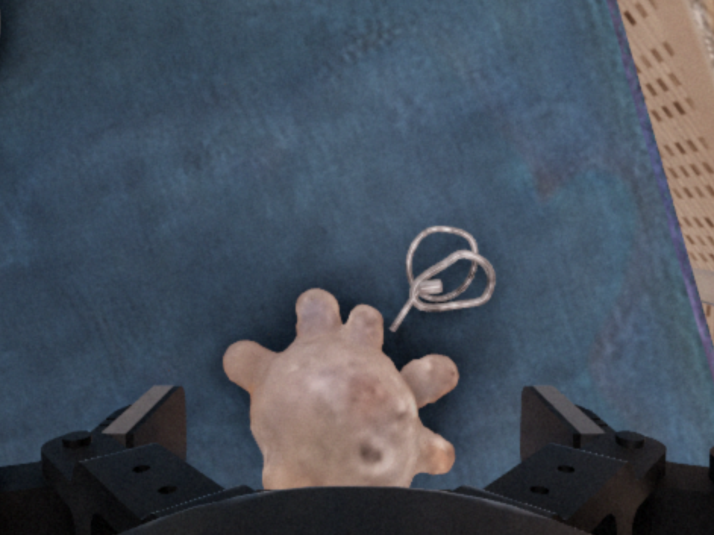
1. For this image, determine the depth of the beige plush keychain at (308, 435).
197mm or so.
2. The surface at (537, 412) is how far from the camera?
Depth: 146mm.
3. how far away is the surface at (281, 484) from the camera in this shot
It's 199mm away.
4. distance the beige plush keychain at (308, 435) and the surface at (616, 455)
That's roughly 109mm.
5. Give me the range from the camera to the surface at (417, 437).
211mm from the camera.
6. Would the surface at (695, 149) be farther from the viewpoint than the surface at (616, 455)? Write 1 for yes and 0 for no.
1
7. the depth at the surface at (645, 519)?
Maybe 110mm.
8. How far off is the surface at (622, 488) from whoever took this picture?
93mm from the camera.
